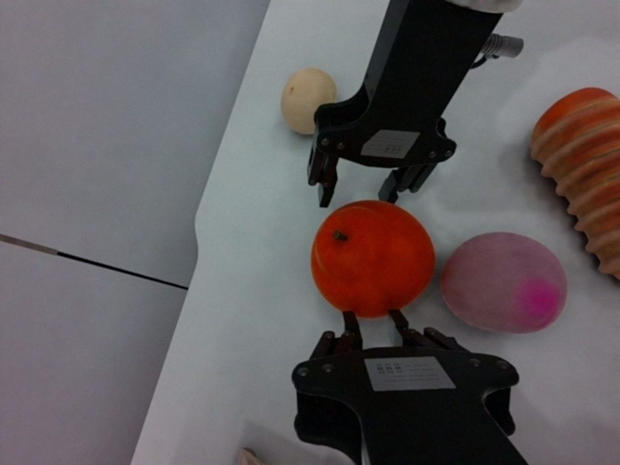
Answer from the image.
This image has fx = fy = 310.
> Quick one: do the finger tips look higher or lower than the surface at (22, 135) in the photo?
lower
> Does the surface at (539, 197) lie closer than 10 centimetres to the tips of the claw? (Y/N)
N
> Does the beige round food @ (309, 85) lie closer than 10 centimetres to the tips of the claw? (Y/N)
N
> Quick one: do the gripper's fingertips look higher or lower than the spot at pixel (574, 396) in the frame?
higher
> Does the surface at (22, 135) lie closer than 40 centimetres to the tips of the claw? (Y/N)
Y
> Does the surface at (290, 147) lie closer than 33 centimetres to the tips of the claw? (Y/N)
Y
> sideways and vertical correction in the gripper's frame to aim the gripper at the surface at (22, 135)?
22.5 centimetres left and 11.7 centimetres up
